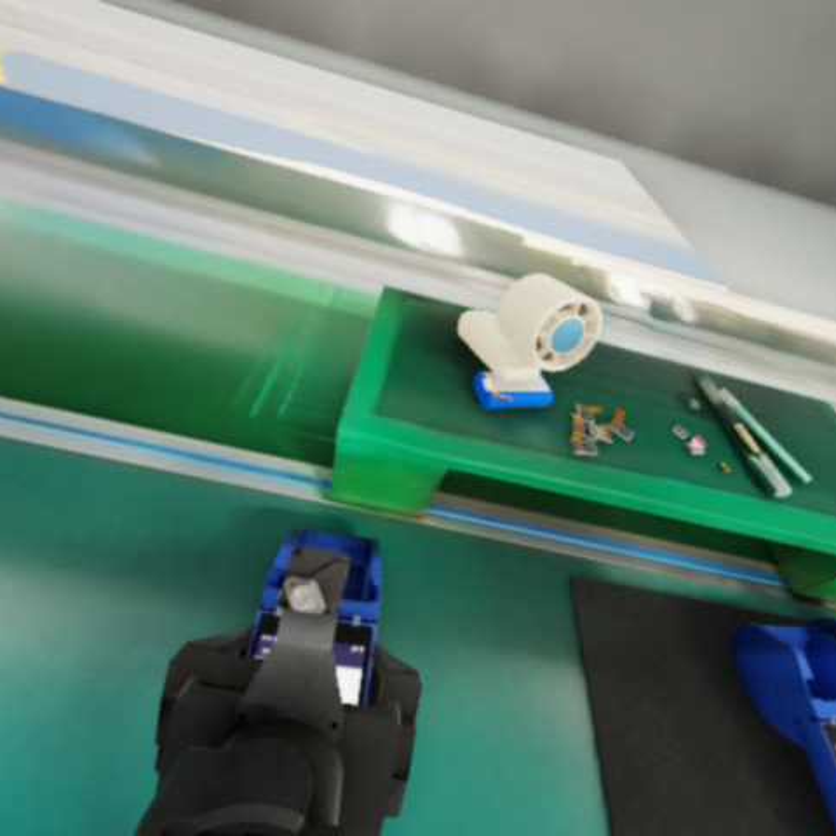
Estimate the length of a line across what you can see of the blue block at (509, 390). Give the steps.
Physical span ≈ 7.2 cm
Edge pixels: (475, 390), (551, 390)
Apparent span = 551 − 475 = 76 px
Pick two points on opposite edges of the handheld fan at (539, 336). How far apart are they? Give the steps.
Physical span ≈ 7.9 cm
Edge pixels: (509, 287), (559, 370)
Apparent span = √((559 − 509)² + (370 − 287)²) = 97 px
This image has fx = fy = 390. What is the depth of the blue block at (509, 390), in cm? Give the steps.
Distance from the camera = focal length × physical span ÷ apparent span = 390 × 7.2 ÷ 76 = 36.9 cm
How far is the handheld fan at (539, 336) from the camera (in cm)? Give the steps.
Distance from the camera = focal length × physical span ÷ apparent span = 390 × 7.9 ÷ 97 = 31.8 cm
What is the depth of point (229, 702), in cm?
17.5
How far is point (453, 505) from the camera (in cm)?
41.1
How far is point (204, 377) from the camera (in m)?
0.454
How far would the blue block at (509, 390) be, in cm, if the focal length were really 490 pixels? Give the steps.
Distance from the camera = focal length × physical span ÷ apparent span = 490 × 7.2 ÷ 76 = 46.4 cm
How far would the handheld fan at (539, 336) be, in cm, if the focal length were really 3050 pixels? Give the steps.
Distance from the camera = focal length × physical span ÷ apparent span = 3050 × 7.9 ÷ 97 = 248.4 cm
